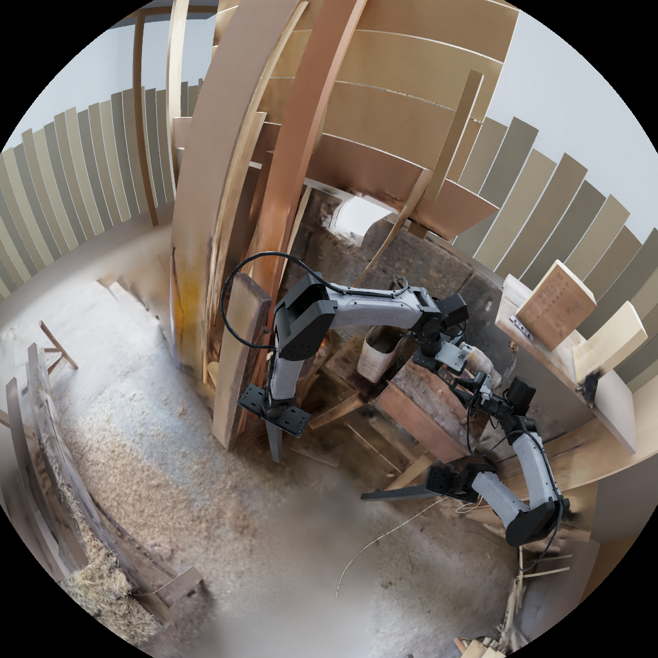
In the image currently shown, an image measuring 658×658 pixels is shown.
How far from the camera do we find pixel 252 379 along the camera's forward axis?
112.8 centimetres

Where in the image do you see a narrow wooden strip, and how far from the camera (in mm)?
(426, 174), 690 mm

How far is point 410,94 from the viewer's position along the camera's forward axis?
1.790 ft

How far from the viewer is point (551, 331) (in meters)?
0.51

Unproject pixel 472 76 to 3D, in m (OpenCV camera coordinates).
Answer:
(0.402, -0.706, 0.383)

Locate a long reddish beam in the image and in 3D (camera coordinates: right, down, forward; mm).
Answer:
[289, 157], at (-126, -549, 687)

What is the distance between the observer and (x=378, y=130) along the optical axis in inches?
27.27

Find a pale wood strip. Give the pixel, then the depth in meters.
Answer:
(245, 136), 0.767 meters

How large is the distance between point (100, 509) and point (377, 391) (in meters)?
1.40

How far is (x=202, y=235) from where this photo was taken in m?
1.05

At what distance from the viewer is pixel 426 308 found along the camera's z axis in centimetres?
44.6

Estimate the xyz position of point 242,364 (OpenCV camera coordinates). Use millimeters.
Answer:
(-353, 143, 1004)

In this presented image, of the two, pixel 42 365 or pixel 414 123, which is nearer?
pixel 414 123

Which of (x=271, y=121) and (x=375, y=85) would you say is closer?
(x=375, y=85)

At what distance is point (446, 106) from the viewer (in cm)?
51.5

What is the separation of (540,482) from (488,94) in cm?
99.1

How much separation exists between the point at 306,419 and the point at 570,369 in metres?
0.81

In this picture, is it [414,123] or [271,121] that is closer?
[414,123]

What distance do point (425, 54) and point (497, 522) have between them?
2372 millimetres

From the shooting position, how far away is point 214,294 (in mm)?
1455
